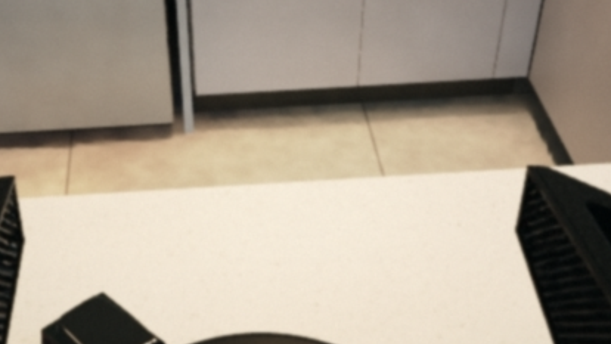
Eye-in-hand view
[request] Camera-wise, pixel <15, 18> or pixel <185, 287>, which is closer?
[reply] pixel <185, 287>
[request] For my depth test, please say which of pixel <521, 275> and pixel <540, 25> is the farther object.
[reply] pixel <540, 25>
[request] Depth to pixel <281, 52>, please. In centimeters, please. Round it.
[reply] approx. 193 centimeters
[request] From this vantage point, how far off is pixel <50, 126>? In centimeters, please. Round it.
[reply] approx. 194 centimeters
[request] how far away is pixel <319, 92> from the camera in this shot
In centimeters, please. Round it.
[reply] approx. 208 centimeters
